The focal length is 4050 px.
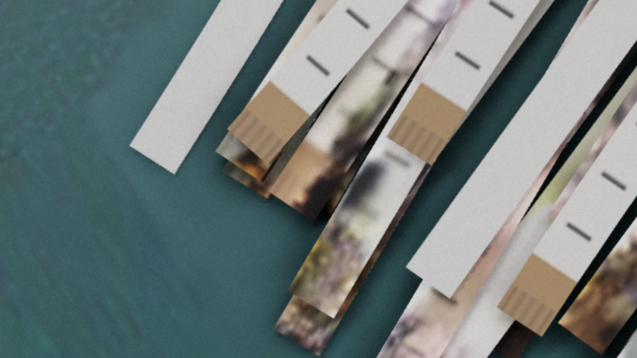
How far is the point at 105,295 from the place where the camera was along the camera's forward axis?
0.725 m

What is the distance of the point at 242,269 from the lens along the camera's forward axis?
724mm

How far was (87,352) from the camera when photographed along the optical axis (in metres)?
0.724

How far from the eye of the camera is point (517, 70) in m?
0.724

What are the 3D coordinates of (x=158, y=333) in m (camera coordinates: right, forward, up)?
(-0.029, 0.724, -0.028)

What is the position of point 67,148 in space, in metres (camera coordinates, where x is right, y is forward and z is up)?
(-0.045, 0.726, 0.005)

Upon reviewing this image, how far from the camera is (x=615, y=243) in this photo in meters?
0.722

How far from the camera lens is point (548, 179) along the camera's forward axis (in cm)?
72.3

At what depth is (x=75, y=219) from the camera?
0.725m

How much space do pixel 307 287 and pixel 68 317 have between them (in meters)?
0.044

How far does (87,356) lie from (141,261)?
1.9 centimetres

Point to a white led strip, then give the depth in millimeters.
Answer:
(605, 187), 712 millimeters

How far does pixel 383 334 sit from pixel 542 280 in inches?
1.24

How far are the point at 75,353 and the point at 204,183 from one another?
3.8 cm

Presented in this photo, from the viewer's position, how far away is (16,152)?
0.726 metres
